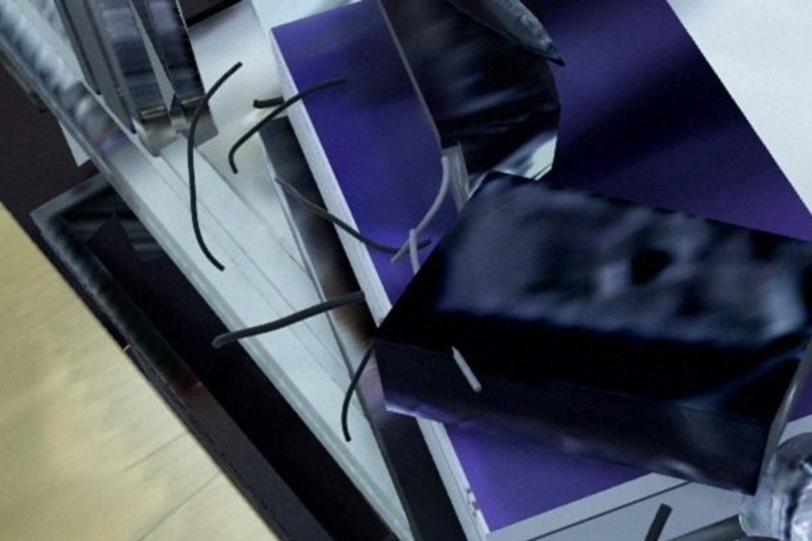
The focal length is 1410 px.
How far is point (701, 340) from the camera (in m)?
0.474
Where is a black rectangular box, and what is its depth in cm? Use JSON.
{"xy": [572, 320], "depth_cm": 48.1}
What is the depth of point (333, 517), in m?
1.122
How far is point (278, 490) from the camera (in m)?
0.858
